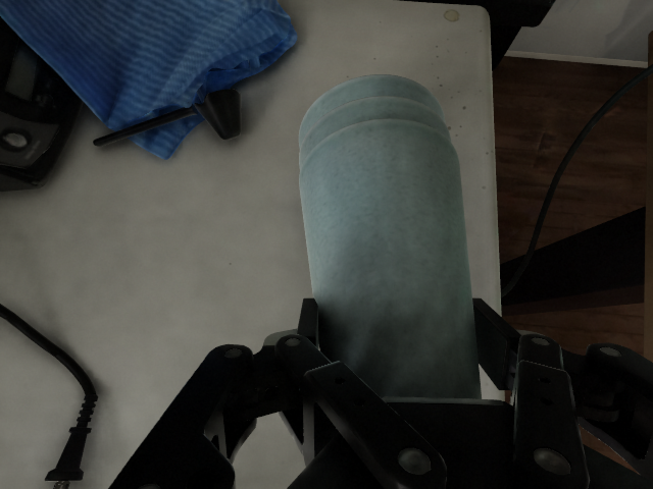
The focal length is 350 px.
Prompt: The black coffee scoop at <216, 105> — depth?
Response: 9.4 inches

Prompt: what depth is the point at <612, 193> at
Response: 50.2 inches

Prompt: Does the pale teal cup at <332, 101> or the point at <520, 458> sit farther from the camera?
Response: the pale teal cup at <332, 101>

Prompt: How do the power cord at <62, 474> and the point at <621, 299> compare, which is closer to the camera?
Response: the power cord at <62, 474>

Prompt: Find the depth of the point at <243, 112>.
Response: 10.6 inches

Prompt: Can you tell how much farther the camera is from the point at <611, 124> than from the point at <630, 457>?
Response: 49.0 inches

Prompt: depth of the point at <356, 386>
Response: 3.4 inches

